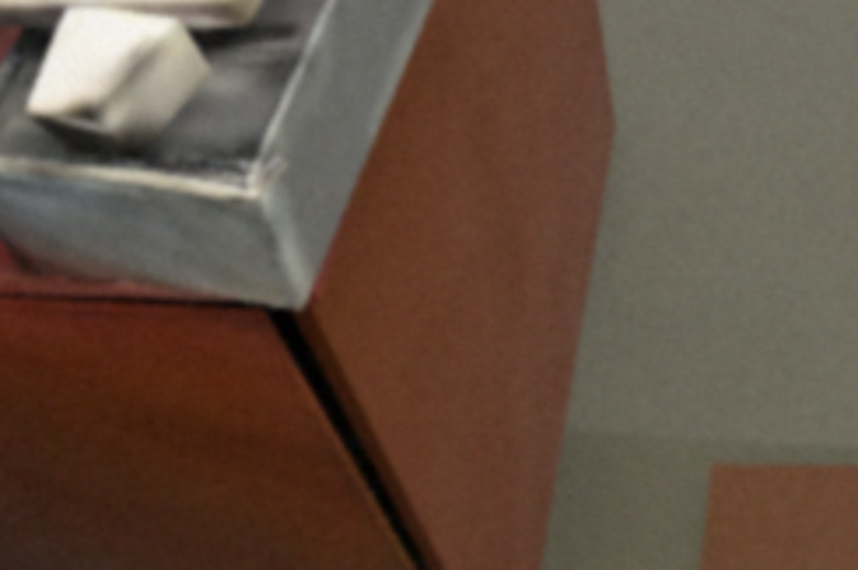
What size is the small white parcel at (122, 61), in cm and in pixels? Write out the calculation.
Actual size ≈ 10.2 cm
Edges: (56, 139), (161, 17)
Size in the image = √((161 − 56)² + (139 − 17)²) = 161 px
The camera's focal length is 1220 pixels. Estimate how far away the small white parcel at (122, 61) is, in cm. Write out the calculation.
Distance from the camera = focal length × actual size ÷ size in the image = 1220 × 10.2 ÷ 161 = 77.3 cm
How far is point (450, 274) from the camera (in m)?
1.26
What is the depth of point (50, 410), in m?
1.11
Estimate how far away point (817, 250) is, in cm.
192.3
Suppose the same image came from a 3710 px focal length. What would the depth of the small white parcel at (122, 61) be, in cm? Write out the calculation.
Distance from the camera = focal length × actual size ÷ size in the image = 3710 × 10.2 ÷ 161 = 235.0 cm
